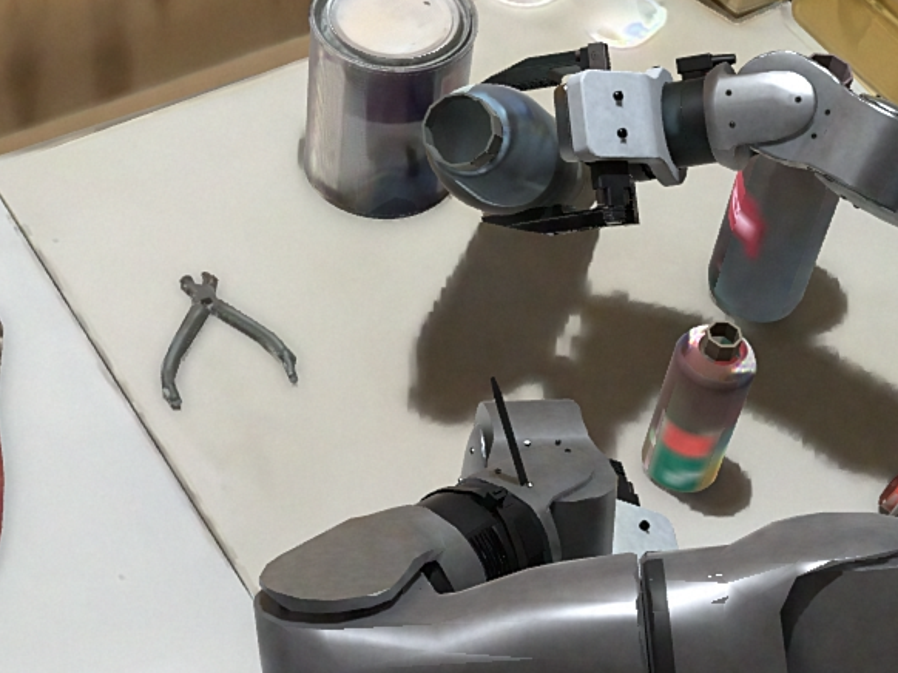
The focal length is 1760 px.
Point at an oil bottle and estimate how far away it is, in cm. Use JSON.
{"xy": [722, 369], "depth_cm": 97.0}
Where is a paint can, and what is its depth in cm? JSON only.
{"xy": [372, 161], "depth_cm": 114.6}
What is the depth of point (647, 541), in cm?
88.0
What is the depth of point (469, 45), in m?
1.11
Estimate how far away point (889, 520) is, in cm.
63.1
